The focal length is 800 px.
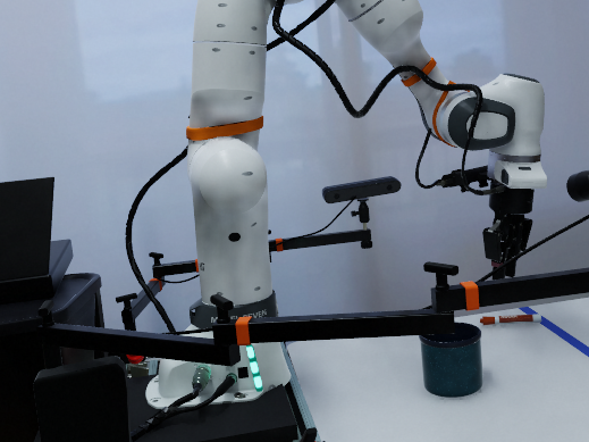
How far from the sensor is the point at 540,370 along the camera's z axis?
1.338 m

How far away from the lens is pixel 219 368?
1224 mm

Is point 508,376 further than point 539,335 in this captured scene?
No

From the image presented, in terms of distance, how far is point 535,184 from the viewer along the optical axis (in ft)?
4.185

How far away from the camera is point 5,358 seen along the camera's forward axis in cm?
114.9

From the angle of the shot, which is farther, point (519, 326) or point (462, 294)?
point (519, 326)

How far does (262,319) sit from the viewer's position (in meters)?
0.860

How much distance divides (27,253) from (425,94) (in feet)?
2.281

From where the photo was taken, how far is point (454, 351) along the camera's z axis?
49.36 inches

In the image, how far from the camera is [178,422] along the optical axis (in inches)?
45.75

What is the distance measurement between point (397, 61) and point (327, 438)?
2.014 ft

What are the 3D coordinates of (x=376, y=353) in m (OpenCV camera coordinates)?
(0.153, 0.245, 1.501)

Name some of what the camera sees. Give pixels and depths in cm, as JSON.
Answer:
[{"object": "dark teal mug", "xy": [456, 378], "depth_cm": 126.2}, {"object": "black storage container", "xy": [67, 294], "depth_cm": 127.6}]

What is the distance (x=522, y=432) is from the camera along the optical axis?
113.6 cm

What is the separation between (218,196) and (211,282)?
0.540 feet

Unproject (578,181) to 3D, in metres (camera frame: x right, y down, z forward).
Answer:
(0.284, -0.039, 0.782)

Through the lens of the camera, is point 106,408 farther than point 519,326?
No

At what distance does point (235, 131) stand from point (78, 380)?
439 mm
